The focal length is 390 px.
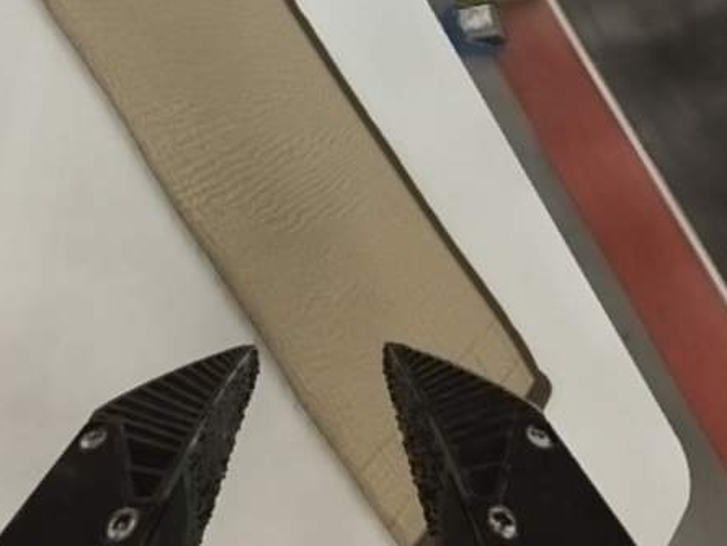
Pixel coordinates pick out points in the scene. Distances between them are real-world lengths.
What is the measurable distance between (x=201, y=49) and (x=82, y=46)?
6.9 cm

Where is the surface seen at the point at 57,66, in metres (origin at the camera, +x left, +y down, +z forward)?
(0.173, -0.117, 0.198)

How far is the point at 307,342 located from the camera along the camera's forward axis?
0.757 feet

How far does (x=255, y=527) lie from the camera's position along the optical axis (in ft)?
0.660

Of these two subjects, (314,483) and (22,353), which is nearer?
(22,353)

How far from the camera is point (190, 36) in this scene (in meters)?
0.238

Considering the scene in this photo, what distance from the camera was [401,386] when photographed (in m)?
0.119

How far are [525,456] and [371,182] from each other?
22.4cm

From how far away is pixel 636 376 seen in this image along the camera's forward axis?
383 millimetres

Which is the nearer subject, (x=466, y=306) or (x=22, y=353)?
(x=22, y=353)

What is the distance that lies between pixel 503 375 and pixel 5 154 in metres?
0.333

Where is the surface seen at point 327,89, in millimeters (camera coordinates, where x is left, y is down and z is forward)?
(28, -139, 283)

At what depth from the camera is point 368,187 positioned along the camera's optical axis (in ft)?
0.919

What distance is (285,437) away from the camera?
0.217 meters

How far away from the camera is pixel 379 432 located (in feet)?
0.791

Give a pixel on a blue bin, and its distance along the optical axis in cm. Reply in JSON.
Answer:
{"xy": [463, 43], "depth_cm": 170.0}

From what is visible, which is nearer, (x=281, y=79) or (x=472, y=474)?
(x=472, y=474)

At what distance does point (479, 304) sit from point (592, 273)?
1.741 metres
